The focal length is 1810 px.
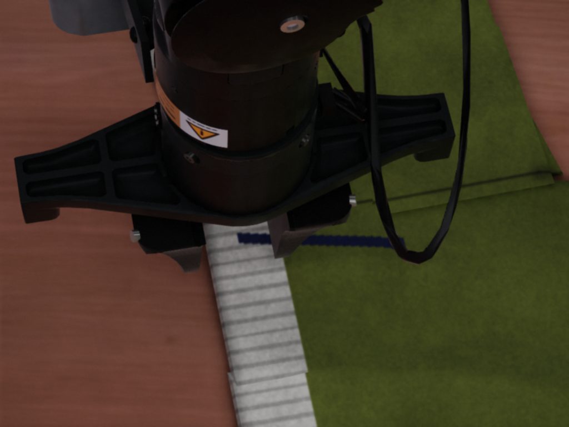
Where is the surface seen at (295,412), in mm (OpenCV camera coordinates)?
(5, 84, 764)

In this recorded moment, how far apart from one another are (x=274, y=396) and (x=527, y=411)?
0.354 feet

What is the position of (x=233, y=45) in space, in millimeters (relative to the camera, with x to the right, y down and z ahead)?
(-16, -51, 552)

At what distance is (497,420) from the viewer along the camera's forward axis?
766 millimetres

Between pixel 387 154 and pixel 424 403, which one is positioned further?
pixel 424 403

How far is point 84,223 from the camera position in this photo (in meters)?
0.81

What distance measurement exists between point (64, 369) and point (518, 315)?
0.650ft

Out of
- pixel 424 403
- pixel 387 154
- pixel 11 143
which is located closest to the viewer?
pixel 387 154

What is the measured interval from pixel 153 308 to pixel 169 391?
40 millimetres

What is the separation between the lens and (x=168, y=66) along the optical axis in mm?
600

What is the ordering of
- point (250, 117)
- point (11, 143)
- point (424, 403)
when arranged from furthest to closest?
point (11, 143)
point (424, 403)
point (250, 117)

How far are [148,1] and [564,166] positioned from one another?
9.94 inches

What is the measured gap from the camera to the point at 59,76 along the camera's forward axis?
84.8cm

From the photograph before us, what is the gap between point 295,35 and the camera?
555mm

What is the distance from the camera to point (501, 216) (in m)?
0.81

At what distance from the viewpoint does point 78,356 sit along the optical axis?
30.62 inches

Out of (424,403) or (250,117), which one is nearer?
(250,117)

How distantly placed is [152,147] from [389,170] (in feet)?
0.52

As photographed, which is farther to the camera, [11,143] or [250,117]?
[11,143]

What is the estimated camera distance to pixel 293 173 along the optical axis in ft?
2.19

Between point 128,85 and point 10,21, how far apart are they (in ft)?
0.22

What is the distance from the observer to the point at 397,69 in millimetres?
846

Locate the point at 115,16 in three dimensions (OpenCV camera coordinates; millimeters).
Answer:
(-64, -75, 691)
